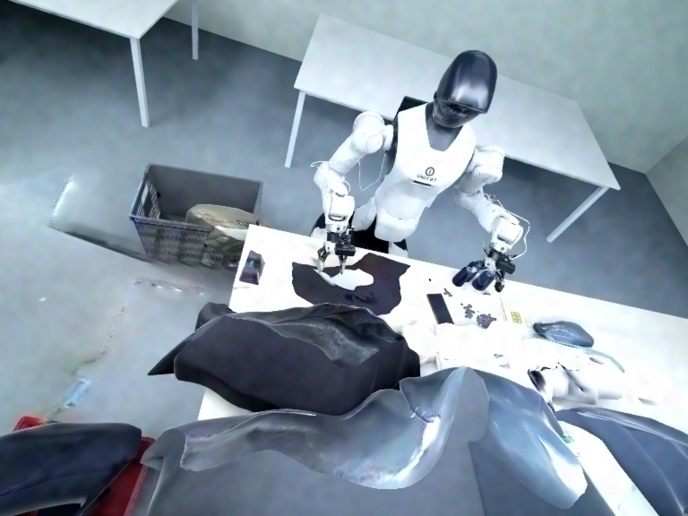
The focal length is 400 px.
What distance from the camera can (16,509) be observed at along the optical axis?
123.5 cm

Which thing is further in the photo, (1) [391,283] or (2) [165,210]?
(2) [165,210]

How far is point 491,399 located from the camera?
1.216m

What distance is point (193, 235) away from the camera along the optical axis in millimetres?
2168

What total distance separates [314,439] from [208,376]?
39.2cm

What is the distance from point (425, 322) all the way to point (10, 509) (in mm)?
1516

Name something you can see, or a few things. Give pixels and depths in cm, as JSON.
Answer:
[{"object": "grey-purple holder", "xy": [258, 263], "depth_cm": 162.1}, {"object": "black clothes", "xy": [327, 363], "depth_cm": 122.5}, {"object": "dark grey plastic crate", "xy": [168, 224], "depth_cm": 206.8}]

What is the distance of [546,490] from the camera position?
1.050m

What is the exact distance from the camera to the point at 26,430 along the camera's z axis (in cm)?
137.2

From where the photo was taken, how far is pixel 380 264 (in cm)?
183.8

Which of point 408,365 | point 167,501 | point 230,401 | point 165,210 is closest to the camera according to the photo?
point 167,501

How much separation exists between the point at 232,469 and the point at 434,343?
2.892 feet

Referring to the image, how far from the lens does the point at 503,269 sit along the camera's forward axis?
1.492 meters

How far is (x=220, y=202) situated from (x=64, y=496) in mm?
1661

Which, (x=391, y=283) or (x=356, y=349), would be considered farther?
(x=391, y=283)

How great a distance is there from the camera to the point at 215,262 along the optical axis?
7.883 ft

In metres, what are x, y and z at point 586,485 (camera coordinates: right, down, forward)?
(0.666, 0.624, 1.099)

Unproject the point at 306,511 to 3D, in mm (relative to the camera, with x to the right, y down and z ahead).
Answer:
(-92, 625, 987)
